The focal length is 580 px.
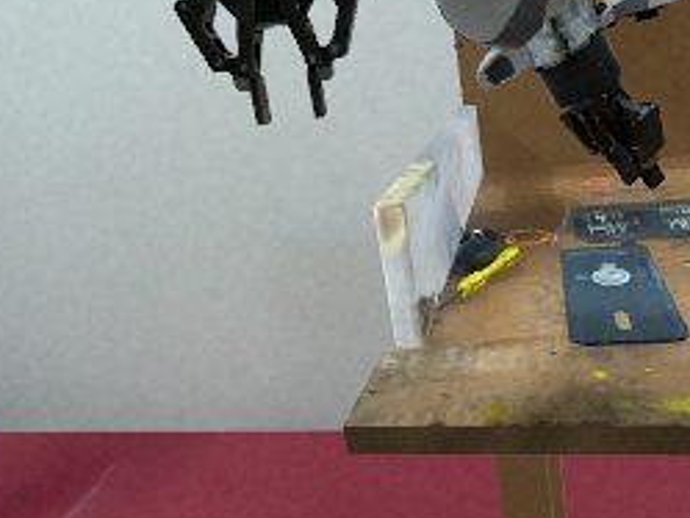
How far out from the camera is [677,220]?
20.76 inches

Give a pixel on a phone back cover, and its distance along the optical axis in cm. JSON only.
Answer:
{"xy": [655, 308], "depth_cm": 40.4}

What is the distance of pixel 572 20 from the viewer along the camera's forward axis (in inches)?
18.67

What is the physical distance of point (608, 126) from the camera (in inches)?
20.96

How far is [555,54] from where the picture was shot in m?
0.49

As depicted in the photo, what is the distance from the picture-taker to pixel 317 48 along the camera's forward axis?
17.87 inches

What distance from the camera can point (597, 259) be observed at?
0.50 m

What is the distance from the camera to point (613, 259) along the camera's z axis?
0.49 m

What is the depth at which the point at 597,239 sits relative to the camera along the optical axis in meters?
0.53
